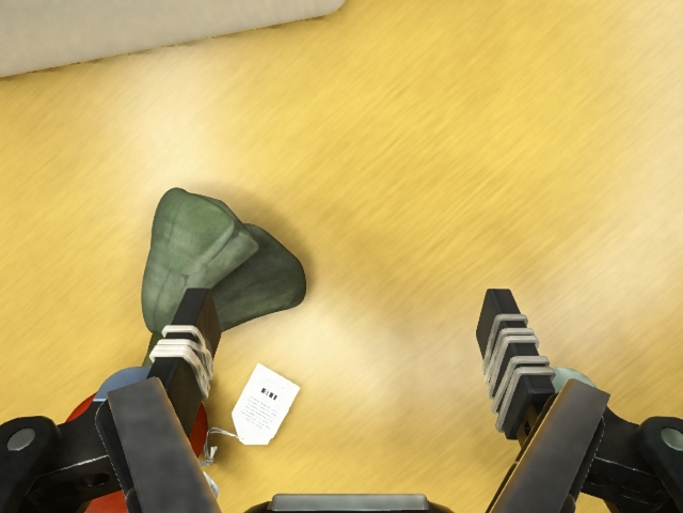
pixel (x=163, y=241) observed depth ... 236 millimeters
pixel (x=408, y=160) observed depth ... 274 millimeters
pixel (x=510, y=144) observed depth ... 271 millimeters
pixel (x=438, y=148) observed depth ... 273 millimeters
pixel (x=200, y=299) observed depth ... 125 millimeters
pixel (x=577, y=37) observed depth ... 267 millimeters
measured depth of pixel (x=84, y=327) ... 287 millimeters
